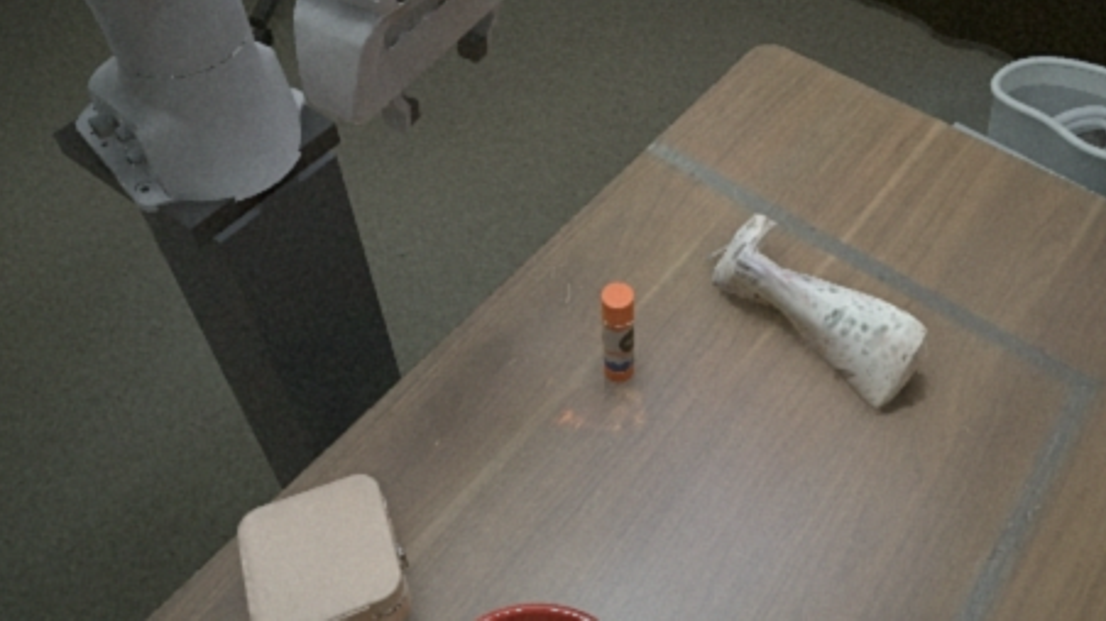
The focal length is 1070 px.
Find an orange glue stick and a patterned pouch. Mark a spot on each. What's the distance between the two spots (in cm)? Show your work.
Orange glue stick: pixel (617, 367), depth: about 87.2 cm
Patterned pouch: pixel (857, 321), depth: about 87.2 cm
Gap in the image plane: about 19.8 cm
Depth gap = 87.2 - 87.2 = 0.0 cm
Straight-line distance = sqrt(gap in the image plane^2 + depth gap^2) = sqrt(19.8^2 + 0.0^2) = 19.8 cm
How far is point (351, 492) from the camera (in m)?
0.760
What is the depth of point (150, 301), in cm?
198.3
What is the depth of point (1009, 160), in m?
1.082
